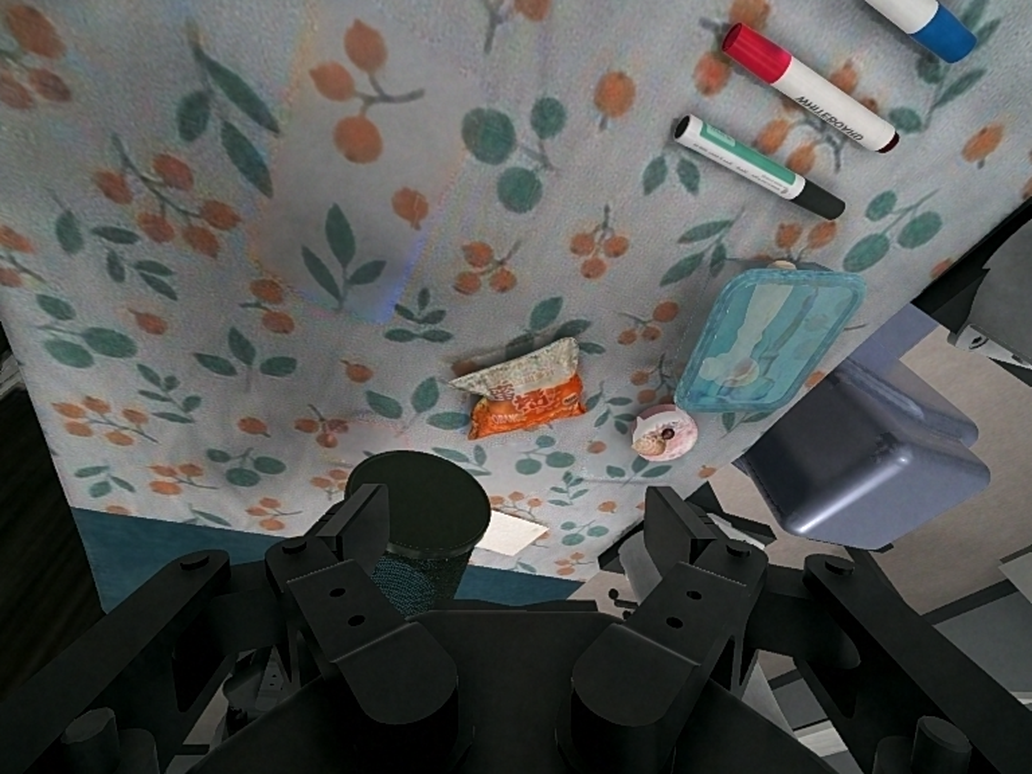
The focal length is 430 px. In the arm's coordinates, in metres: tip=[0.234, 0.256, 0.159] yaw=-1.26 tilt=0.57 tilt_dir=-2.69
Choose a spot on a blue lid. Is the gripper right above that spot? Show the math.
Blue lid: at (739, 346)
Going straight down, the gripper lands at: (491, 235)
Gap right in the image ≈ 0.200 m
Gap up in the image ≈ -0.081 m
Image right, in the arm's axes = (cos(yaw), sin(yaw)) = (cos(-1.26), sin(-1.26)) = (0.306, -0.952)
Image up, in the arm's axes = (-sin(yaw), cos(yaw)) = (0.952, 0.306)
Move = gap right × image right + gap up × image up = 0.200 × (0.306, -0.952) + (-0.081) × (0.952, 0.306) = (-0.016, -0.215) m
Target = tip + move = (0.234, 0.256) + (-0.016, -0.215) = (0.218, 0.041) m
Distance to move = √((-0.016)² + (-0.215)²) = 0.216 m
Lined up (within 0.02 m)? 0.216 ≥ 0.02, so no
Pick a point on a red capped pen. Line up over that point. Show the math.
Red capped pen: at (840, 117)
Going straight down, the gripper lands at: (491, 235)
Gap right in the image ≈ 0.224 m
Gap up in the image ≈ 0.076 m
Image right, in the arm's axes = (cos(yaw), sin(yaw)) = (cos(-1.26), sin(-1.26)) = (0.306, -0.952)
Image up, in the arm's axes = (-sin(yaw), cos(yaw)) = (0.952, 0.306)
Move = gap right × image right + gap up × image up = 0.224 × (0.306, -0.952) + 0.076 × (0.952, 0.306) = (0.141, -0.190) m
Target = tip + move = (0.234, 0.256) + (0.141, -0.190) = (0.375, 0.066) m
Distance to move = √(0.141² + (-0.190)²) = 0.237 m
Lined up before the move (within 0.02 m)? 0.237 ≥ 0.02, so no
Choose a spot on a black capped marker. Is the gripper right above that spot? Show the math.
Black capped marker: at (690, 131)
Going straight down, the gripper lands at: (491, 235)
Gap right in the image ≈ 0.126 m
Gap up in the image ≈ 0.070 m
Image right, in the arm's axes = (cos(yaw), sin(yaw)) = (cos(-1.26), sin(-1.26)) = (0.306, -0.952)
Image up, in the arm's axes = (-sin(yaw), cos(yaw)) = (0.952, 0.306)
Move = gap right × image right + gap up × image up = 0.126 × (0.306, -0.952) + 0.070 × (0.952, 0.306) = (0.105, -0.099) m
Target = tip + move = (0.234, 0.256) + (0.105, -0.099) = (0.339, 0.157) m
Distance to move = √(0.105² + (-0.099)²) = 0.144 m
Lined up (within 0.02 m)? 0.144 ≥ 0.02, so no
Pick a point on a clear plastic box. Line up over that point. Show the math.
Clear plastic box: at (694, 329)
Going straight down, the gripper lands at: (491, 235)
Gap right in the image ≈ 0.172 m
Gap up in the image ≈ -0.080 m
Image right, in the arm's axes = (cos(yaw), sin(yaw)) = (cos(-1.26), sin(-1.26)) = (0.306, -0.952)
Image up, in the arm's axes = (-sin(yaw), cos(yaw)) = (0.952, 0.306)
Move = gap right × image right + gap up × image up = 0.172 × (0.306, -0.952) + (-0.080) × (0.952, 0.306) = (-0.024, -0.188) m
Target = tip + move = (0.234, 0.256) + (-0.024, -0.188) = (0.210, 0.068) m
Distance to move = √((-0.024)² + (-0.188)²) = 0.190 m
Lined up before the move (within 0.02 m)? 0.190 ≥ 0.02, so no
